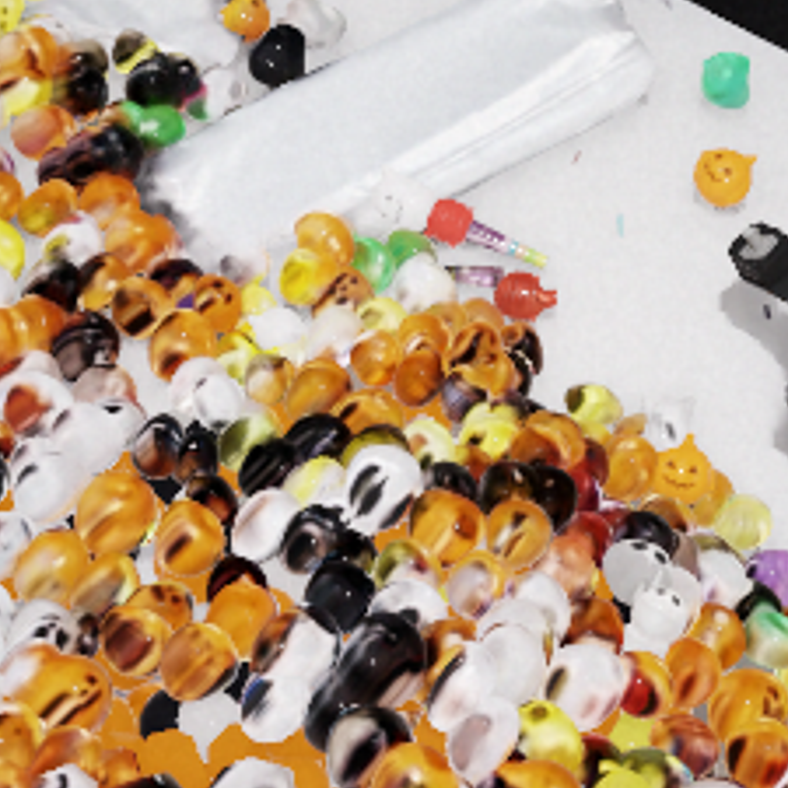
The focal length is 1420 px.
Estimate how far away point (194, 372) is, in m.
0.794
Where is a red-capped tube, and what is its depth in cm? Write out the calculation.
Position in the image: (513, 295)
Endpoints: (460, 266), (544, 307)
Apparent span = sqrt((544 - 460)^2 + (307 - 266)^2) = 93 px
Physical span ≈ 5.7 cm
Depth = focal length * physical span / apparent span = 1420 * 5.7 / 93 = 87.0 cm
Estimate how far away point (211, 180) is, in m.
0.882
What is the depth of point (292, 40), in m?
0.917
